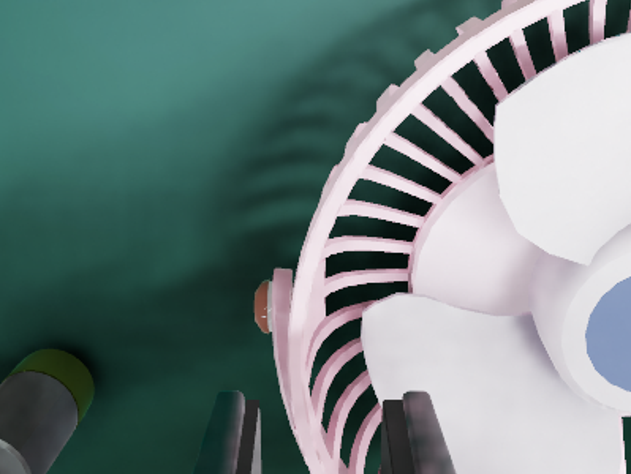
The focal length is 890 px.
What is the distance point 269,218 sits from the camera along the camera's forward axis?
0.242 m

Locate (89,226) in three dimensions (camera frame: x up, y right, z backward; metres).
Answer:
(0.003, -0.062, -0.243)

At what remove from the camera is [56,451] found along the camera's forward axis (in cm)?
22.7

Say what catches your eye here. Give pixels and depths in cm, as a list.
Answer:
- pink fan [516, 323]: 21.0 cm
- small hammer [56, 394]: 23.4 cm

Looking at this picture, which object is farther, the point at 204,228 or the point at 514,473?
the point at 204,228

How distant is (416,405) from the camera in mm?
130

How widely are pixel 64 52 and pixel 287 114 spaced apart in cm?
5.9

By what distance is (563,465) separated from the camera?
0.204 meters

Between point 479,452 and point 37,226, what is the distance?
13.1 centimetres

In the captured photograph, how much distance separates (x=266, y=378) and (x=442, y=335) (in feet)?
0.225

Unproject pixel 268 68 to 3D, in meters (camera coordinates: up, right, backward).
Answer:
(0.043, -0.012, -0.228)

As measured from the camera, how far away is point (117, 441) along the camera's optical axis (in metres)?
0.266

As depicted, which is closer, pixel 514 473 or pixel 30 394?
pixel 514 473

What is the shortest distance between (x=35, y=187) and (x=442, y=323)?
0.376ft

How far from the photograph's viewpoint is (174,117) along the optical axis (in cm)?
23.2

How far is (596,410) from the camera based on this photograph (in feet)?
0.657

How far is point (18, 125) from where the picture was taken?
0.233 meters
